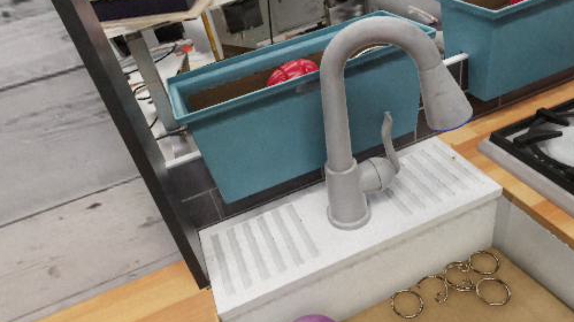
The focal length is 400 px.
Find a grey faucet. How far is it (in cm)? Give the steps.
Position in the image: (341, 214)
Edge pixels: (326, 195), (371, 192)
Size in the image = √((371 - 326)² + (195 - 192)²) = 45 px
Real size ≈ 4.7 cm
Depth = focal length · real size / size in the image = 400 · 4.7 / 45 = 41.8 cm
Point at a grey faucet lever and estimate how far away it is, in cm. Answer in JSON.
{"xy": [384, 165], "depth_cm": 41.0}
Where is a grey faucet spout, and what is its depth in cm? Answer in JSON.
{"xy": [444, 91], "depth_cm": 31.2}
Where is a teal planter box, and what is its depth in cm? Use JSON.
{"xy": [498, 68], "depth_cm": 45.6}
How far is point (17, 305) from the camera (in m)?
0.39
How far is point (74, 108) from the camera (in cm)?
31.9
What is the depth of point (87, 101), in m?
0.32
